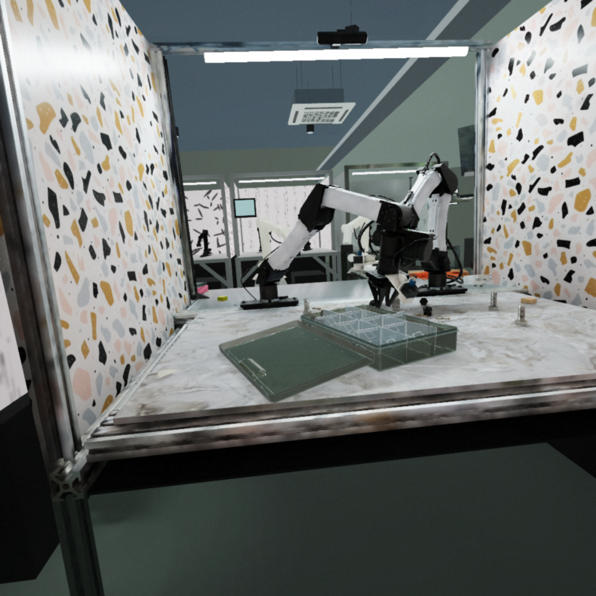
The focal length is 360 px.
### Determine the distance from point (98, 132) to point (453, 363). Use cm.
87 centimetres or so.

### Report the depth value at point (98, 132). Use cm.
Maybe 79 centimetres.

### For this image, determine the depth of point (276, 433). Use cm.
Close to 52 centimetres.

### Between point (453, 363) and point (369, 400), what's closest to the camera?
Looks like point (369, 400).

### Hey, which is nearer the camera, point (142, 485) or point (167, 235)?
It looks like point (142, 485) is nearer.

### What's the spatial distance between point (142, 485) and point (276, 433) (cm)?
19 centimetres or so.

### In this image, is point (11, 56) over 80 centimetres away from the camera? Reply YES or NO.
NO

